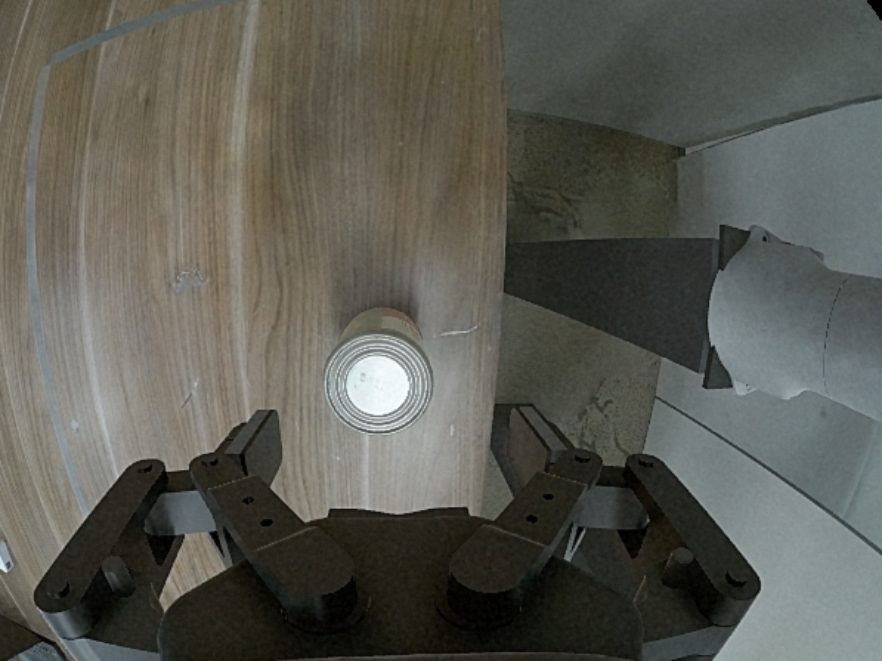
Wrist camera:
**Please determine how far apart the soup can at (361, 373) and the black laptop at (53, 655) are. A rough figure will do.**
Best guess: 44 in.

**Estimate the distance between the camera and the black laptop at (53, 655). A rough figure will do.**
Maybe 21 in.

**How far is the soup can from me, looking through this camera? A rough figure will do.**
Maybe 9 in.

